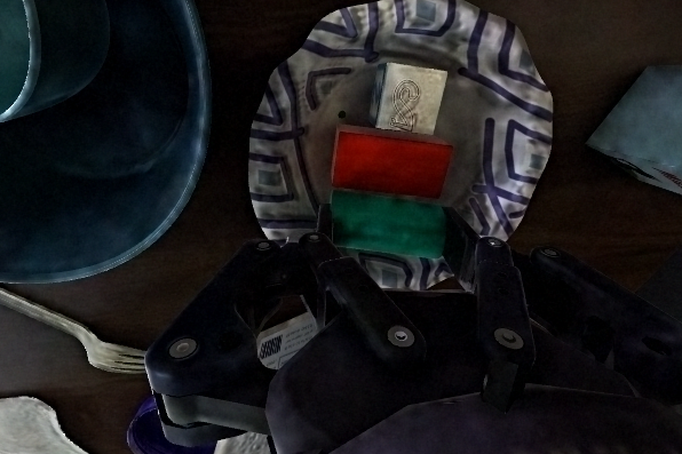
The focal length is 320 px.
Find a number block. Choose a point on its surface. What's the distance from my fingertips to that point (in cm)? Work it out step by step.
Where the fingertips would meet: at (384, 218), depth ≈ 17.3 cm
Number block: at (412, 106), depth ≈ 15.2 cm
Forward = object depth - fingertip depth = 15.2 - 17.3 = -2.1 cm
Right of the fingertips ≈ 1.1 cm
Down from the fingertips ≈ -5.4 cm
Distance = sqrt(forward^2 + right^2 + down^2) = sqrt((-2.1)^2 + 1.1^2 + (-5.4)^2) = 5.9 cm
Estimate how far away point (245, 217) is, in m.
0.205
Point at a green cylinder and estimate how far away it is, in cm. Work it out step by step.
Location: (387, 233)
Edges: (383, 252), (391, 196)
Size in pixels = sqrt((391 - 383)^2 + (252 - 196)^2) = 57 px
Real size ≈ 2.9 cm
Distance = focal length * real size / size in pixels = 320 * 2.9 / 57 = 16.3 cm
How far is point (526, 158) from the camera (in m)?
0.162
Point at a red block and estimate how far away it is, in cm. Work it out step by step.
Location: (380, 157)
Edges: (333, 154), (447, 169)
Size in pixels = sqrt((447 - 333)^2 + (169 - 154)^2) = 115 px
Real size ≈ 6.0 cm
Distance = focal length * real size / size in pixels = 320 * 6.0 / 115 = 16.7 cm
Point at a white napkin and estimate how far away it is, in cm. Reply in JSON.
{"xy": [9, 435], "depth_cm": 26.1}
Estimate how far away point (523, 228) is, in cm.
21.8
